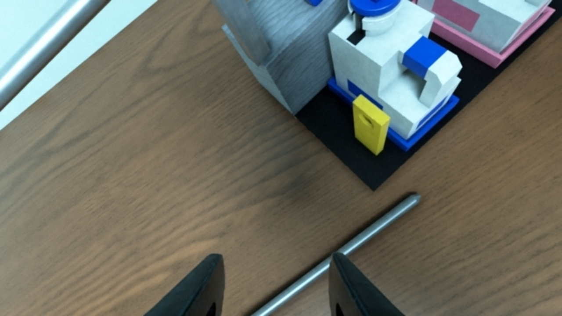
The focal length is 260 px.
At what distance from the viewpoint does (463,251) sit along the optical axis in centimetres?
20.4

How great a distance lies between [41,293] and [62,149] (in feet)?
0.59

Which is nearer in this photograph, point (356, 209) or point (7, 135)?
point (356, 209)

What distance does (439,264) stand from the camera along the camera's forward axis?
0.21m

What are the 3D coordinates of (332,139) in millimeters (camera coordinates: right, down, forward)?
(49, -17, 252)

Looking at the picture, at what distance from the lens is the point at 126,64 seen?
1.215ft

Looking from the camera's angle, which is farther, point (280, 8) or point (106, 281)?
point (106, 281)

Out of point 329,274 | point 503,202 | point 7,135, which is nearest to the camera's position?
point 329,274

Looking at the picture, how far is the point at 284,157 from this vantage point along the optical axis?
26.6 cm

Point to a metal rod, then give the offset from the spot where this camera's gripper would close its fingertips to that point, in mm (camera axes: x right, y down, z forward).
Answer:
[377,224], offset (81, 16, 125)

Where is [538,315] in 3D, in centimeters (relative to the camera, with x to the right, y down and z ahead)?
(17.7, 10.8, 18.2)

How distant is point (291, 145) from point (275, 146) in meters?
0.02

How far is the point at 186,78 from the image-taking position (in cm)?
33.2

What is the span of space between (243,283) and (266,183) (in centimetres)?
9.5

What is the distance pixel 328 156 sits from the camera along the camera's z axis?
25.4cm

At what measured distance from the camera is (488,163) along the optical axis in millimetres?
214

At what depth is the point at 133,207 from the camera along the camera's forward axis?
11.94 inches

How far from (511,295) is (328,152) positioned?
0.17 metres
